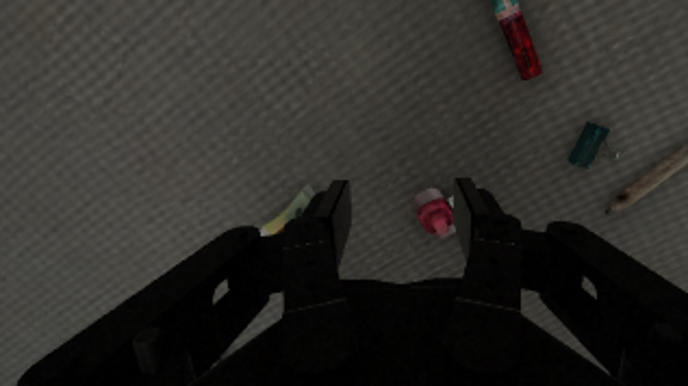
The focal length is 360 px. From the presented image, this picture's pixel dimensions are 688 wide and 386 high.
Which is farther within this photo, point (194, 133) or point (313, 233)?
point (194, 133)

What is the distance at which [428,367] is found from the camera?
65 millimetres

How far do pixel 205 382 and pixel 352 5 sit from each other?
24.0cm

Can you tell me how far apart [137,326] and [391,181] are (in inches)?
8.88

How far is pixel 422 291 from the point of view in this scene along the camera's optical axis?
0.084 metres

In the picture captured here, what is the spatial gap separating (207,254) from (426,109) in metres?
0.202

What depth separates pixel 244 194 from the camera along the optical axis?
0.316m

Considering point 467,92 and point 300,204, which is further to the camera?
point 300,204

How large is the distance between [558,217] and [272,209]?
242 mm

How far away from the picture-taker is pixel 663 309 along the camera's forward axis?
6.8 cm

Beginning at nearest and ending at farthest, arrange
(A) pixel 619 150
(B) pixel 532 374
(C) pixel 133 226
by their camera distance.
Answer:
(B) pixel 532 374 → (A) pixel 619 150 → (C) pixel 133 226

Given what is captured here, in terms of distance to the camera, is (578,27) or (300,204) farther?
(300,204)

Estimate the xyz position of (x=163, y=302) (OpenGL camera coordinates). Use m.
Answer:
(-0.039, -0.023, -0.090)

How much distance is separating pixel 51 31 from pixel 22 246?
0.653 ft

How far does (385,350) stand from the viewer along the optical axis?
7.0cm

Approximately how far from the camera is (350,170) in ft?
0.957

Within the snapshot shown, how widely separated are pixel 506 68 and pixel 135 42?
275 mm

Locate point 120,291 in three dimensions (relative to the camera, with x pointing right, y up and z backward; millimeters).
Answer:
(-201, -87, -379)

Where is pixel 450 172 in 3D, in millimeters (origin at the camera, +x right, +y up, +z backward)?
(89, 19, -279)

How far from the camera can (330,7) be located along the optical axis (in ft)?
0.798

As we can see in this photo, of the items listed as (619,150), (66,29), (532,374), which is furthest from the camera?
(66,29)

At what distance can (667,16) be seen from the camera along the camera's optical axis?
0.675 feet

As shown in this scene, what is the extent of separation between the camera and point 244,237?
114 mm
